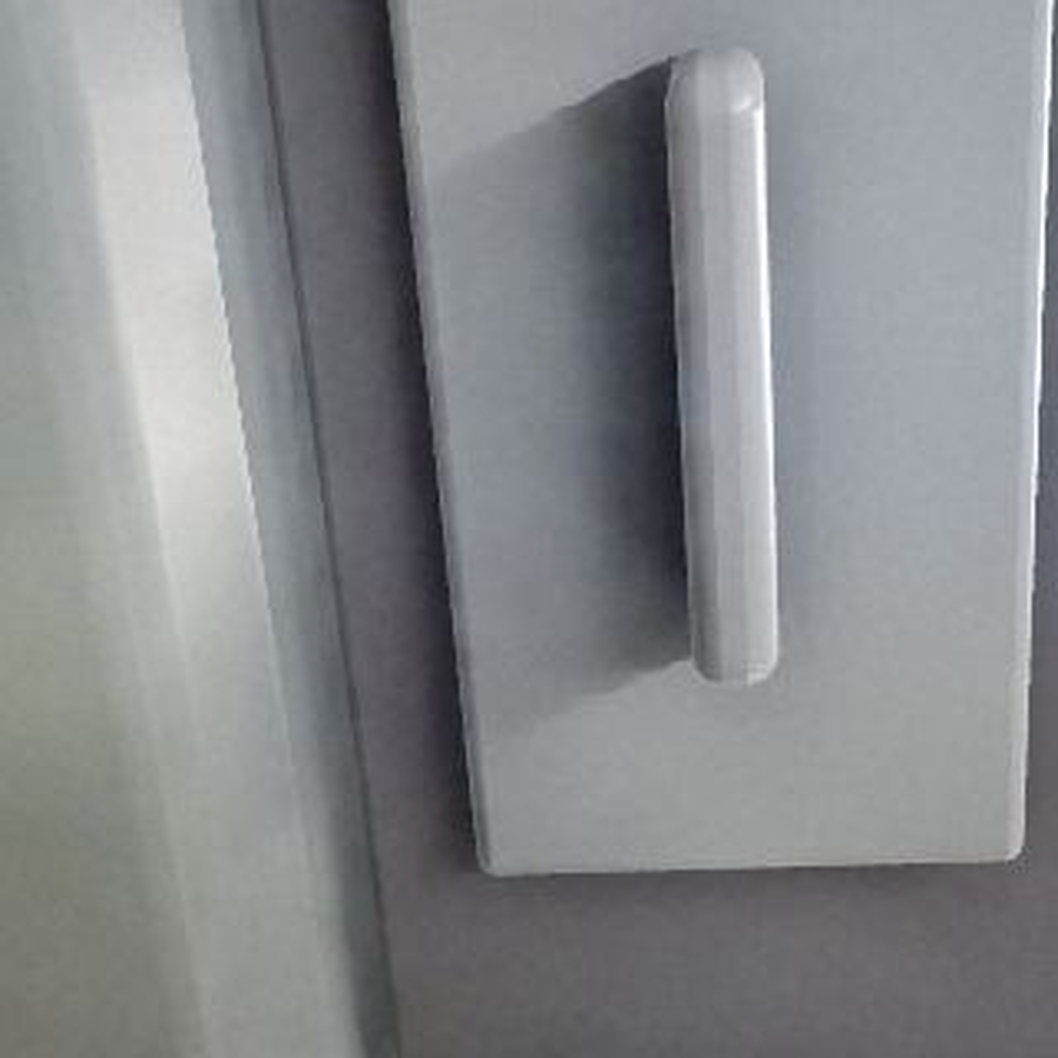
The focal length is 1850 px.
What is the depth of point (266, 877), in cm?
16.5
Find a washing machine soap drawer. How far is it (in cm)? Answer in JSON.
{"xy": [738, 193], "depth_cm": 13.0}
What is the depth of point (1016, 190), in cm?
14.1
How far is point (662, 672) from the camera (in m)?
0.158
